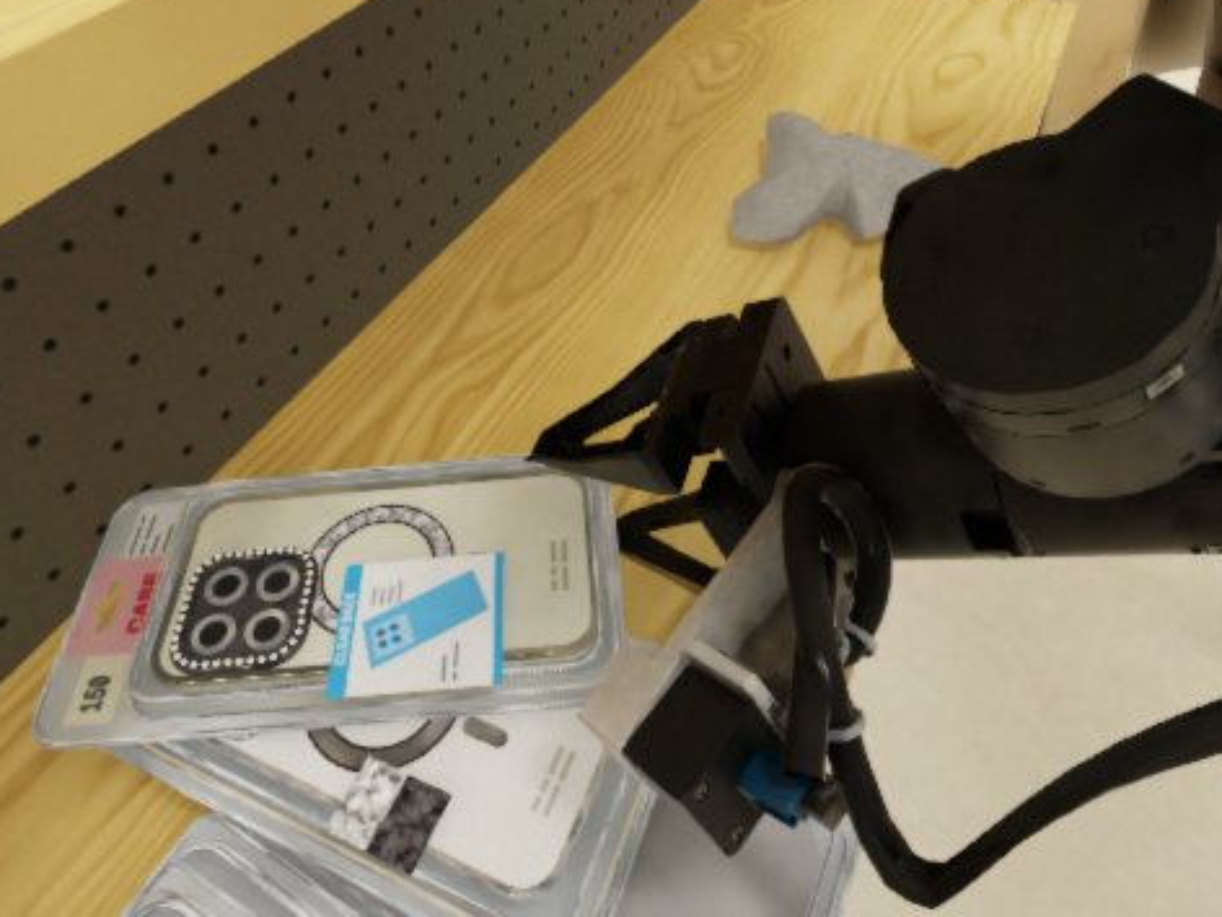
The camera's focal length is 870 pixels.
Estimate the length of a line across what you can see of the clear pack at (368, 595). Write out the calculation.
Real size ≈ 20.5 cm
Edge pixels: (70, 620), (621, 574)
Apparent size = √((621 - 70)² + (620 - 574)²) = 553 px
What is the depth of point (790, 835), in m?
0.266
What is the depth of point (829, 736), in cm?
20.6
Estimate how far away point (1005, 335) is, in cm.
16.1
